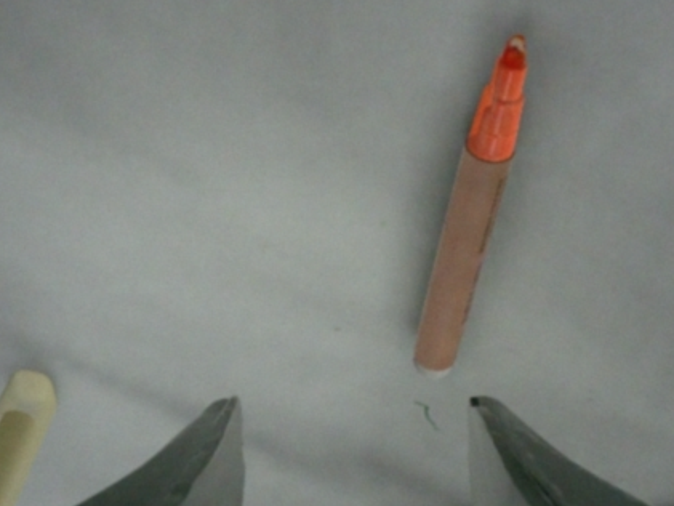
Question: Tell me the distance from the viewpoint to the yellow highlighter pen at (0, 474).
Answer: 0.239 meters

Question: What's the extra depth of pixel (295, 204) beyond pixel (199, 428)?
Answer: 0.072 meters

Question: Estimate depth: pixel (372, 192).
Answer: 0.192 meters

